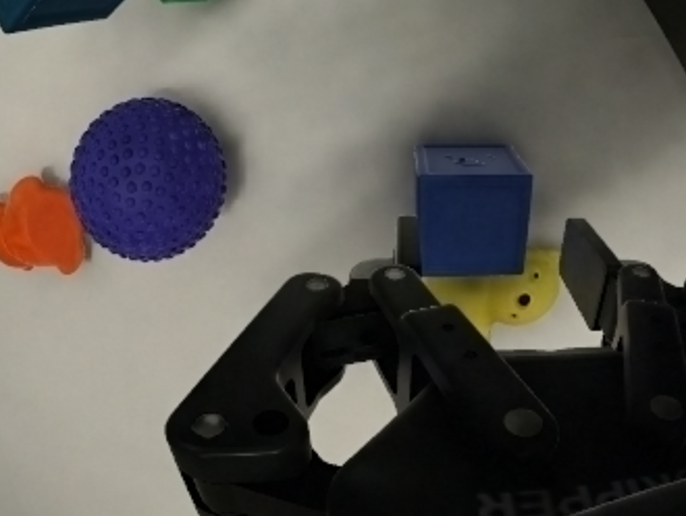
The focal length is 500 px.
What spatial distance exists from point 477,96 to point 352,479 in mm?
228

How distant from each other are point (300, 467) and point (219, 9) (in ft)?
0.795

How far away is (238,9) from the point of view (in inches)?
9.48

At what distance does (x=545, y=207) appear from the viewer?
276 mm

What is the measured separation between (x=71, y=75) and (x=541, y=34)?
280 mm

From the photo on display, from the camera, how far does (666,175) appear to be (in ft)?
0.843

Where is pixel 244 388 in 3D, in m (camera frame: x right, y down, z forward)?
(-0.018, 0.023, 0.085)

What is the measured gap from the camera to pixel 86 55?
0.260m

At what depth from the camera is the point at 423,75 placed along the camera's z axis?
24.8cm

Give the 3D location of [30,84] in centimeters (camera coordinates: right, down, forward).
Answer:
(-21.1, -10.7, 27.2)

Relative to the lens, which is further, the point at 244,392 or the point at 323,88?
the point at 323,88

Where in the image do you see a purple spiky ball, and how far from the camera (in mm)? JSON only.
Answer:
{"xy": [123, 167], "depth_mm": 205}

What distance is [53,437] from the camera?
1.492ft

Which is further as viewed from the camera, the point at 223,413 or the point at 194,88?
the point at 194,88

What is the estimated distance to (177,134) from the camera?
218 millimetres

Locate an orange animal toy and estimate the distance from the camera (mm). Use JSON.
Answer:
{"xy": [34, 217], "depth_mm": 276}

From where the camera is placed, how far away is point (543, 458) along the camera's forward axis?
0.214 feet

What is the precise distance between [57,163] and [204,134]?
0.141m

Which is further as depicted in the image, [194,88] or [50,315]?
[50,315]
